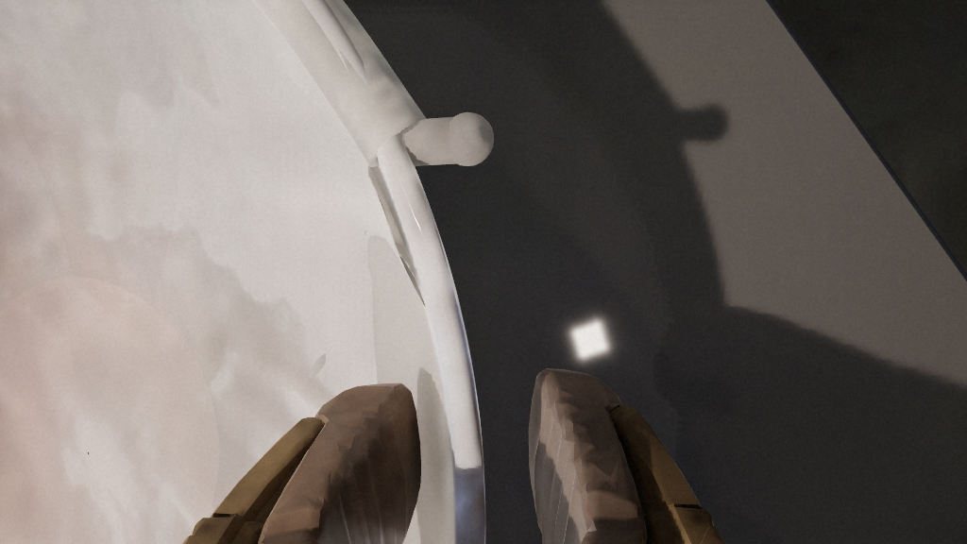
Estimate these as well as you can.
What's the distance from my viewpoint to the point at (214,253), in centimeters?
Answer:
around 22.4 cm
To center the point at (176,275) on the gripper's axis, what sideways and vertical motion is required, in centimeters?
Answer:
left by 8.4 cm, then down by 1.3 cm
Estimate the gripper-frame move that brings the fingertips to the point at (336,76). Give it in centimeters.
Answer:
left by 2.3 cm, then up by 6.3 cm, then forward by 1.0 cm
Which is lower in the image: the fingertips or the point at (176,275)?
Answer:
the fingertips
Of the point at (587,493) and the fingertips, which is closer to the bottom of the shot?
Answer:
the point at (587,493)
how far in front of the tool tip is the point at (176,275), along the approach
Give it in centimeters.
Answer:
around 7.2 cm
